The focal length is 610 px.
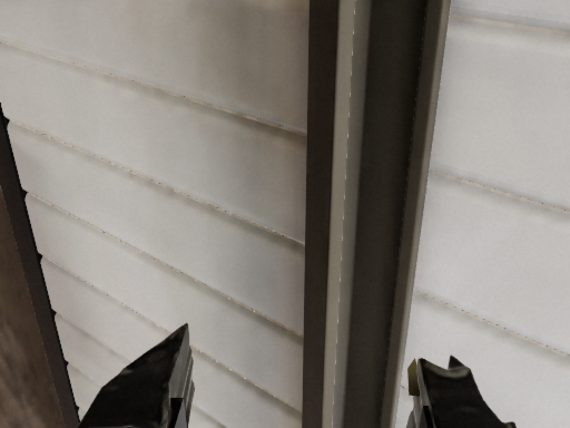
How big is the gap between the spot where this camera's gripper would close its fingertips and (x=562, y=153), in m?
0.053

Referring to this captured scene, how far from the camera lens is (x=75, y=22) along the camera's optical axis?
163mm

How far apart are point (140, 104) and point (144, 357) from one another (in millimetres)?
102

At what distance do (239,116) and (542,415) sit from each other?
0.089 meters

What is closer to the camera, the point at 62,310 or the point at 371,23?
the point at 371,23

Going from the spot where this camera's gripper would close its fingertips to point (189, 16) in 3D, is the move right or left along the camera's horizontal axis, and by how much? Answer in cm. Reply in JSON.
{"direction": "left", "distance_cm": 2.3}

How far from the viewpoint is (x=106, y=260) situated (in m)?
0.207

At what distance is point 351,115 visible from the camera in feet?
0.371

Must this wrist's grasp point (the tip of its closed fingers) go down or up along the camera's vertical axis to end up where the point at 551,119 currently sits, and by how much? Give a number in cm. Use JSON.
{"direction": "up", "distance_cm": 3.4}

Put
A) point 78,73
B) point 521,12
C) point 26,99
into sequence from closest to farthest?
point 521,12
point 78,73
point 26,99

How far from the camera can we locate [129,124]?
0.167 metres

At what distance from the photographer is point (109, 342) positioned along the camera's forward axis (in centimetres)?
23.2

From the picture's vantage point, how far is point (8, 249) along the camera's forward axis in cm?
37.7

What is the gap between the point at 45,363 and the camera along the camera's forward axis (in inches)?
16.91

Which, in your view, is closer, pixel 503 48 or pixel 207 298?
pixel 503 48

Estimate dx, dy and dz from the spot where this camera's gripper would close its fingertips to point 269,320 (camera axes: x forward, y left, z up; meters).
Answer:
(0.083, 0.006, -0.009)

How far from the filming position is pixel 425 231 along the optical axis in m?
0.120

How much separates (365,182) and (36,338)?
35.8 centimetres

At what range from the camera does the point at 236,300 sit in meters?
0.169

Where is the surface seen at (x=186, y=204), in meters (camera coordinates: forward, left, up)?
(0.166, 0.027, 0.003)

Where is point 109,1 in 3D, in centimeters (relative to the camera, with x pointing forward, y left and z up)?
(15.1, 4.3, 5.2)

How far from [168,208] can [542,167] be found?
10.3 centimetres

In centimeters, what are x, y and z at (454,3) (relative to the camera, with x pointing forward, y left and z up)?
(9.8, -2.7, 3.4)

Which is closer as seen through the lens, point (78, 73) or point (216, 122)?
point (216, 122)

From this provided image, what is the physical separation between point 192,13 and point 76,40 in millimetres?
48

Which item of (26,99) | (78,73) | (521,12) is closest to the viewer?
(521,12)
